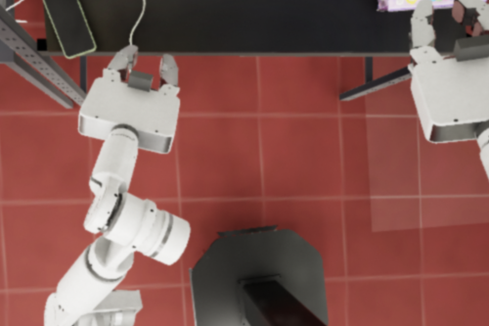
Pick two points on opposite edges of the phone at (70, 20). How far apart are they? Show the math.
True span ≈ 7.8 cm
Endpoints: (53, 27), (84, 15)
Span in pixels = √((84 - 53)² + (27 - 15)²) = 33 px
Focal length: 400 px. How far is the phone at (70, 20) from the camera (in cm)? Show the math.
Distance from the camera = focal length · true span / span in pixels = 400 · 7.8 / 33 = 94.5 cm
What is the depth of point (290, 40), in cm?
102.5
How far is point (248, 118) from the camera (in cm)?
181.1
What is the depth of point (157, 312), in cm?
178.2
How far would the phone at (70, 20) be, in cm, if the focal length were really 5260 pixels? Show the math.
Distance from the camera = focal length · true span / span in pixels = 5260 · 7.8 / 33 = 1243.3 cm
